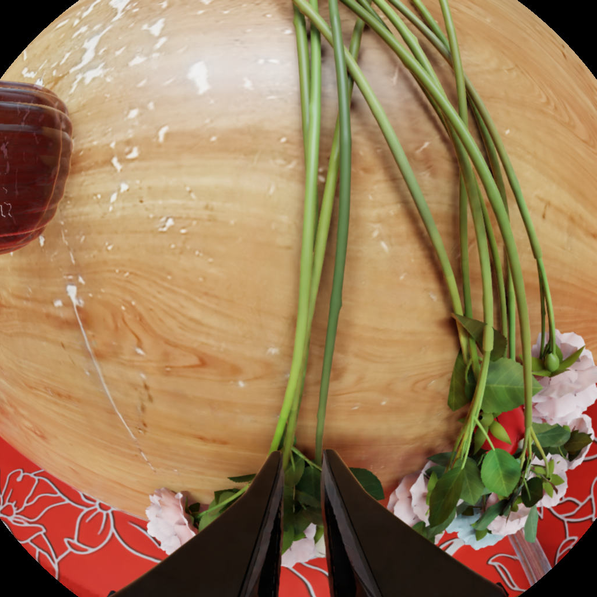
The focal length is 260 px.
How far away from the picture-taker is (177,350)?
0.417 feet

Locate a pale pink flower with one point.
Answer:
(569, 362)

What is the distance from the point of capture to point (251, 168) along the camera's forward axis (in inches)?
3.86

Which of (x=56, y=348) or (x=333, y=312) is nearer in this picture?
(x=333, y=312)

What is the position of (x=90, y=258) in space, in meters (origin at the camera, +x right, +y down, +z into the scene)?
(-0.115, -0.022, 0.107)

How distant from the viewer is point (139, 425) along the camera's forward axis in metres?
0.15

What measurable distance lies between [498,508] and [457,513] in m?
0.05

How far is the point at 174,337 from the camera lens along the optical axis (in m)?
0.12

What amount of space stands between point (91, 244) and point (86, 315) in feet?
0.15

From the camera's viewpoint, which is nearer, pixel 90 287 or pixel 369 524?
pixel 369 524

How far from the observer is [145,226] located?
10.4cm

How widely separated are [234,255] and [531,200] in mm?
177

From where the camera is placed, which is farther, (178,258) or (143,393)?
(143,393)

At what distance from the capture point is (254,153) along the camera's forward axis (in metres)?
0.10

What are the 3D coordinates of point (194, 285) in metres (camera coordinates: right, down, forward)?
(-0.050, -0.006, 0.115)

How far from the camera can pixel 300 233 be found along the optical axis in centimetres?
10.9

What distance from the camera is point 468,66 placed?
0.07m

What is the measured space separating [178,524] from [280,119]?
0.30m
